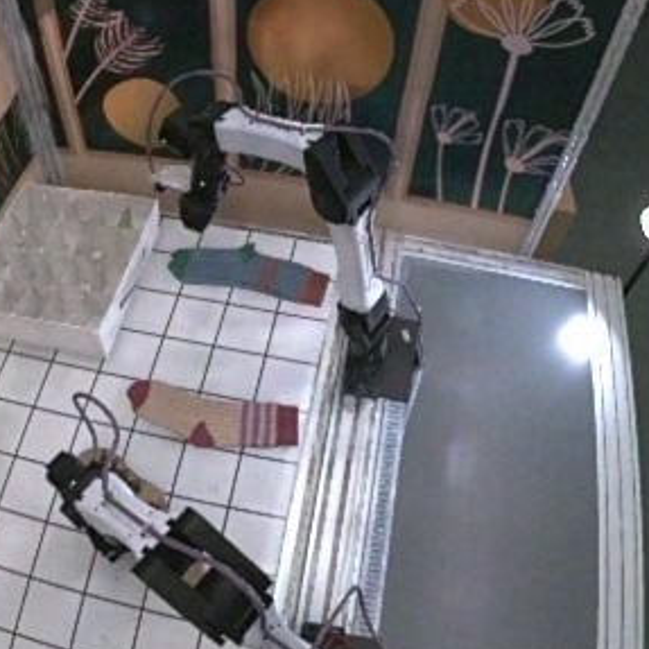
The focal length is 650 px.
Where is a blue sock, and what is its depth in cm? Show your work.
Location: (263, 270)
Edges: (176, 249), (325, 283)
Span in pixels = √((325 - 176)² + (283 - 249)²) = 153 px
Actual span ≈ 31.9 cm
Depth = focal length × actual span / span in pixels = 650 × 31.9 / 153 = 135.5 cm
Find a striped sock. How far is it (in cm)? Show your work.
Location: (231, 423)
Edges: (133, 405), (286, 434)
Span in pixels = √((286 - 133)² + (434 - 405)²) = 156 px
Actual span ≈ 27.9 cm
Depth = focal length × actual span / span in pixels = 650 × 27.9 / 156 = 116.2 cm
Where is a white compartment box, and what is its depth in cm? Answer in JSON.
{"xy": [55, 243], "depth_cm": 122.4}
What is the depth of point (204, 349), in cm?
119.0
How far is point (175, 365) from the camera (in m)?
1.164
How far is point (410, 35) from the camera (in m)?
1.004
